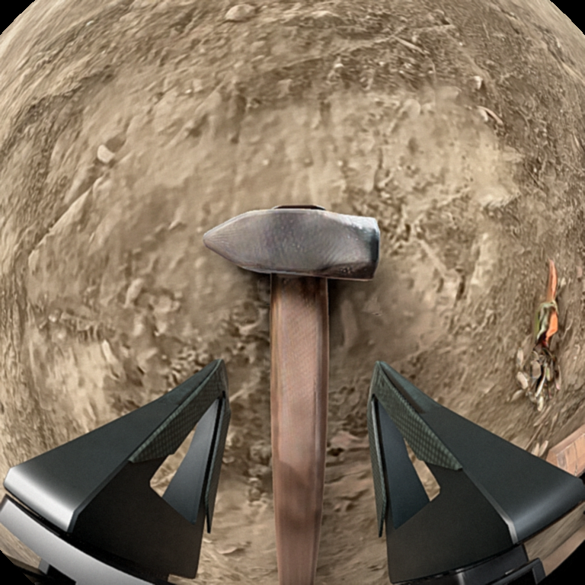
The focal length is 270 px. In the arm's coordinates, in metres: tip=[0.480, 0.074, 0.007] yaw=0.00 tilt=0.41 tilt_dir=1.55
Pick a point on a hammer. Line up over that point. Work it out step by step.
Hammer: at (297, 329)
Spot straight below the gripper: (297, 359)
Gap right in the image ~ 0.000 m
Gap up in the image ~ 0.013 m
Image right, in the arm's axes = (cos(yaw), sin(yaw)) = (cos(0.00), sin(0.00)) = (1.000, 0.000)
Image up, in the arm's axes = (-sin(yaw), cos(yaw)) = (0.000, 1.000)
Move = gap right * image right + gap up * image up = 0.000 * (1.000, 0.000) + 0.013 * (0.000, 1.000) = (0.000, 0.013) m
Target = tip + move = (0.480, 0.074) + (0.000, 0.013) = (0.480, 0.087) m
Length of the move = sqrt(0.000**2 + 0.013**2) = 0.013 m
Lined up before moving (within 0.02 m)? 0.013 < 0.02, so yes
